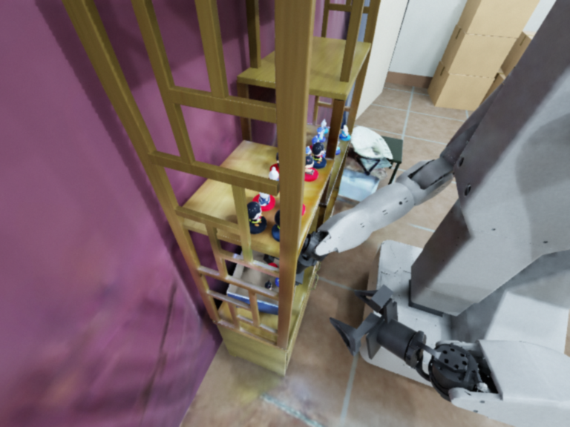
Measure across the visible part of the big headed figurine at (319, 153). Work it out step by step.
Physical size ≈ 6.2 cm
Edges: (319, 141), (319, 168)
Size in the image = 168 − 141 = 27 px
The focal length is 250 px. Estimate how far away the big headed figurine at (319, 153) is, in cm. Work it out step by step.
Distance from the camera = focal length × physical size ÷ size in the image = 250 × 6.2 ÷ 27 = 57.4 cm
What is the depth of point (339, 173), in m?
1.169
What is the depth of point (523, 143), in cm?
45.3
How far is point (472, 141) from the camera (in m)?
0.622
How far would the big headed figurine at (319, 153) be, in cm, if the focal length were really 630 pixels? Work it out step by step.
Distance from the camera = focal length × physical size ÷ size in the image = 630 × 6.2 ÷ 27 = 144.7 cm
